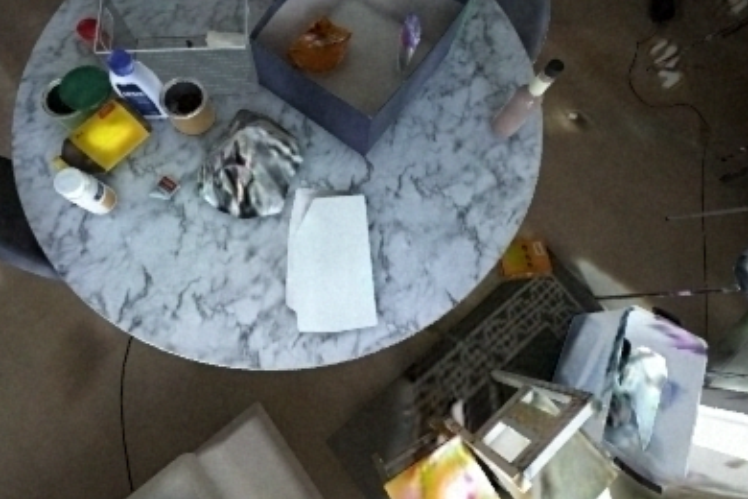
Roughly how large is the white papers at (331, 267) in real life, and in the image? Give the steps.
Real size ≈ 25.4 cm
Opposite edges: (331, 190), (331, 331)
Apparent size = 331 - 190 = 141 px
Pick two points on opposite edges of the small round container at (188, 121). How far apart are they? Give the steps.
Real size ≈ 8.0 cm
Opposite edges: (170, 119), (206, 92)
Apparent size = √((206 - 170)² + (119 - 92)²) = 45 px
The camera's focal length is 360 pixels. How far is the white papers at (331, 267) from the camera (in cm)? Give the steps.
Depth = focal length · real size / apparent size = 360 · 25.4 / 141 = 64.9 cm
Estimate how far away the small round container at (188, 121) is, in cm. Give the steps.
Depth = focal length · real size / apparent size = 360 · 8.0 / 45 = 64.0 cm
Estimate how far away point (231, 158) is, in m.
0.642
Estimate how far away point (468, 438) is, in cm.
101.9
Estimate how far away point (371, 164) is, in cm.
68.9
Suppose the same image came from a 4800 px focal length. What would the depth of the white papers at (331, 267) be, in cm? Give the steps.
Depth = focal length · real size / apparent size = 4800 · 25.4 / 141 = 864.7 cm
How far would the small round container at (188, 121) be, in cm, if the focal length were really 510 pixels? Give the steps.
Depth = focal length · real size / apparent size = 510 · 8.0 / 45 = 90.7 cm
